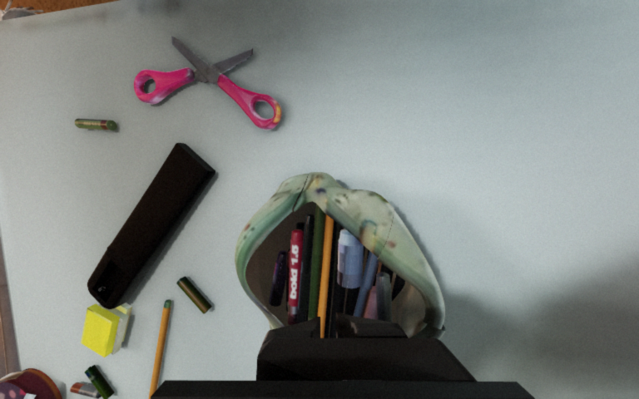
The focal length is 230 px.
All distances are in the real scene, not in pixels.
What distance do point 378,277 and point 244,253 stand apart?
99 mm

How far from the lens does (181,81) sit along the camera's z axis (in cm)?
21.6

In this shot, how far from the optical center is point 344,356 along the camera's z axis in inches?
3.24

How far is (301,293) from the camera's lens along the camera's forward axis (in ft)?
0.612

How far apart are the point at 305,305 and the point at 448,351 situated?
12.5cm

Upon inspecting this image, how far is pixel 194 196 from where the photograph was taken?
224mm

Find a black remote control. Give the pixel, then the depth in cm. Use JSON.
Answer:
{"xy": [180, 169], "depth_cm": 22.1}

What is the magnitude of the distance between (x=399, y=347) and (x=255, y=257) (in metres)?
0.144

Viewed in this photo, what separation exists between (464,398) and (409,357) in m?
0.020

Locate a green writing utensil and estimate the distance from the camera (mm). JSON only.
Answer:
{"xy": [313, 311], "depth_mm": 188}

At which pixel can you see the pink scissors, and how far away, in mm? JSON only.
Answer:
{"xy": [242, 96], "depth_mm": 204}

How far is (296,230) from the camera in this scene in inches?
7.27

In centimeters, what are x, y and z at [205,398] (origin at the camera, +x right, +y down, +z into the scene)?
(-3.0, 5.3, 6.2)

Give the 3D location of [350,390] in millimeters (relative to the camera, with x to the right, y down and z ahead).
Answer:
(9, 53, 64)

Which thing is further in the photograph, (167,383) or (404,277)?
(404,277)

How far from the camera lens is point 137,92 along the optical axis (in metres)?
0.226

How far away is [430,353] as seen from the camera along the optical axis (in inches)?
3.17

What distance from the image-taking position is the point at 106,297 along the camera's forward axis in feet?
0.848

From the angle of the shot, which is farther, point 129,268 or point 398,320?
point 129,268

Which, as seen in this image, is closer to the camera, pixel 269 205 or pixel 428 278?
pixel 428 278

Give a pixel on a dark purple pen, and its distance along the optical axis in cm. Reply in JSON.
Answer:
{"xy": [279, 283], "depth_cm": 19.8}
